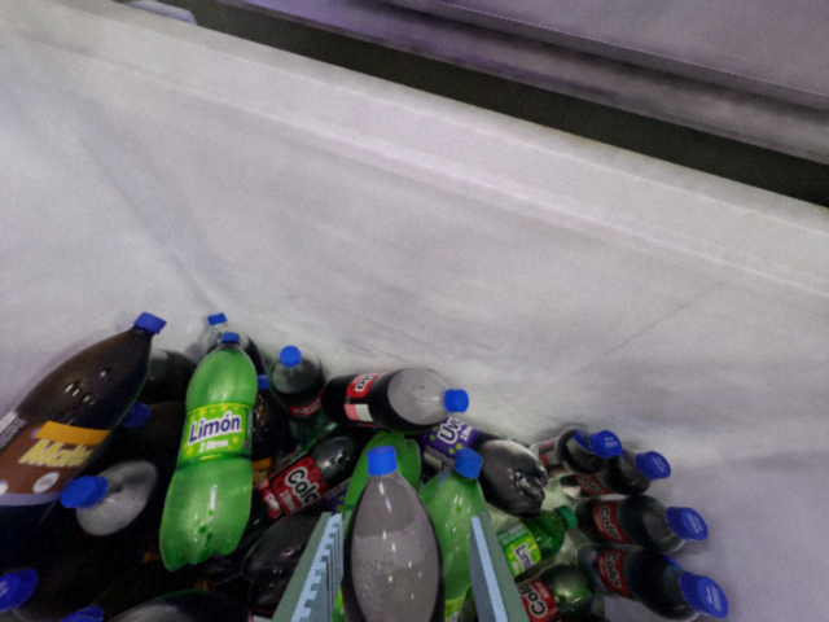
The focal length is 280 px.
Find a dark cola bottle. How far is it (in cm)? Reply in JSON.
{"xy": [349, 404], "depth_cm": 47.0}
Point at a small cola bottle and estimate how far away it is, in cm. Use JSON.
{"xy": [637, 530], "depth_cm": 33.8}
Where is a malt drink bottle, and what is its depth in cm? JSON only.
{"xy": [55, 436], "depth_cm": 29.0}
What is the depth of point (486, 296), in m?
0.266
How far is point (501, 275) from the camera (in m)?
0.241
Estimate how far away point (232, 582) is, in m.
0.451
